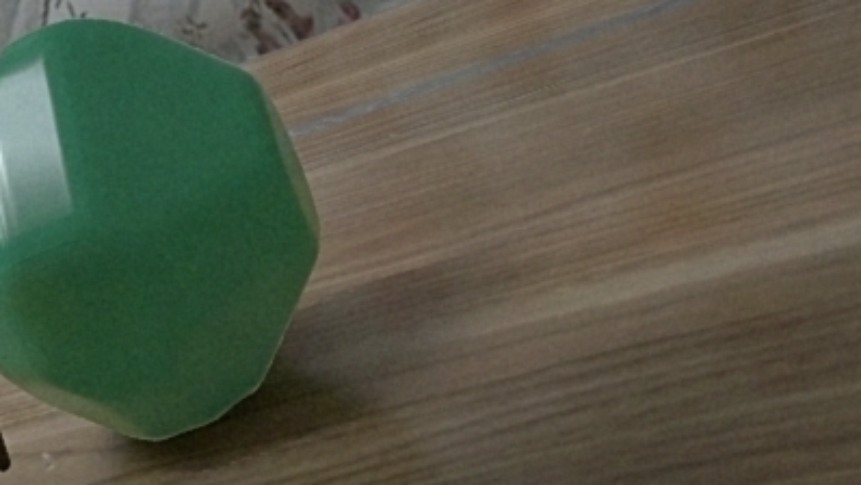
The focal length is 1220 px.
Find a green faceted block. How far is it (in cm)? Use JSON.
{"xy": [169, 230], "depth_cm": 24.3}
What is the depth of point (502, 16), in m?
0.581
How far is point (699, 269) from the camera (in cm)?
24.9
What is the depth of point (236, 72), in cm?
26.9
